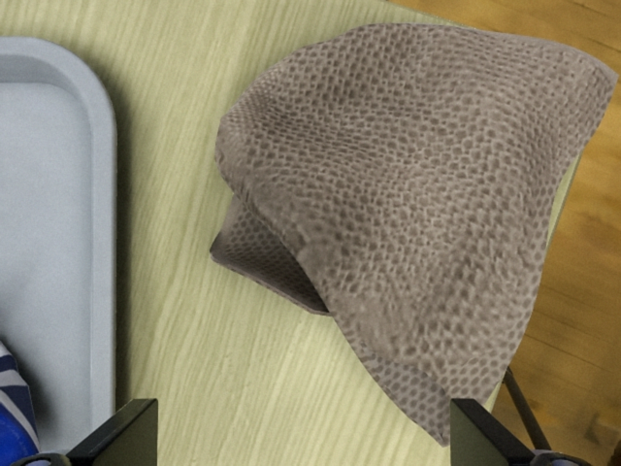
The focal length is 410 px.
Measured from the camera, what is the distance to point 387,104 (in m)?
0.20

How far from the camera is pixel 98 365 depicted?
8.45 inches

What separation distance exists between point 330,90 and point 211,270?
0.375 feet

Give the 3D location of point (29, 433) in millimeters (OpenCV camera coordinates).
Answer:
(-145, 103, 213)

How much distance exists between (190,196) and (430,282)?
0.14 metres

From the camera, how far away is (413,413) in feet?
0.61

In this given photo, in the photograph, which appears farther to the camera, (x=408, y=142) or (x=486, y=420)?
(x=408, y=142)

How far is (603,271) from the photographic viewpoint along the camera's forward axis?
0.91m

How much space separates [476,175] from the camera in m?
0.18

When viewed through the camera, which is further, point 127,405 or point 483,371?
point 483,371

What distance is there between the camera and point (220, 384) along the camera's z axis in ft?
0.76

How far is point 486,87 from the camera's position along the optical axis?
186 mm

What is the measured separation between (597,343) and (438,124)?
3.181 ft

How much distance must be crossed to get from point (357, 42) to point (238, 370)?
182 millimetres

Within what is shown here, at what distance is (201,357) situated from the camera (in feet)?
0.76

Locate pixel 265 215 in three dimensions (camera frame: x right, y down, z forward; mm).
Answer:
(-19, -8, 178)

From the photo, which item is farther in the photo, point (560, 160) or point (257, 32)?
point (257, 32)
